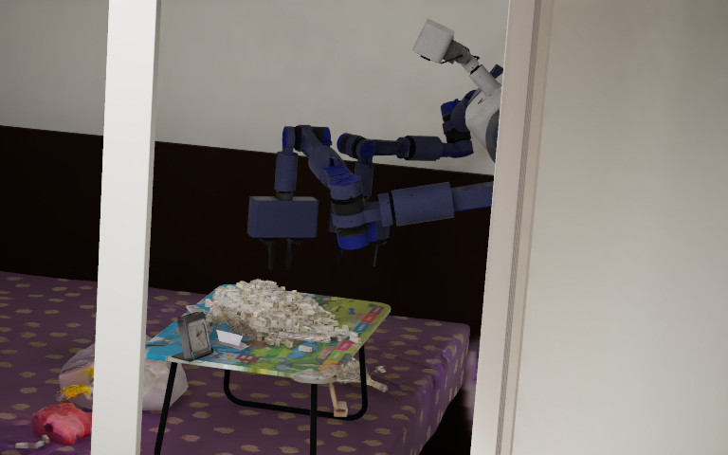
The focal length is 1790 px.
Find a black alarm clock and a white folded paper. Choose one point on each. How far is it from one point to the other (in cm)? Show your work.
Black alarm clock: at (189, 325), depth ≈ 362.0 cm
White folded paper: at (229, 336), depth ≈ 371.9 cm
Offset across the image ≈ 8.0 cm
Depth offset = 371.9 - 362.0 = 9.9 cm
Straight-line distance = √(offset across the image² + depth offset²) = √(8.0² + 9.9²) = 12.7 cm
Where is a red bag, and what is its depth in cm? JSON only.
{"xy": [58, 428], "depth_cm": 389.2}
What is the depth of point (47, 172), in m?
5.245
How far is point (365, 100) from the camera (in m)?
5.059
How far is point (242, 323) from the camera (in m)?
3.793
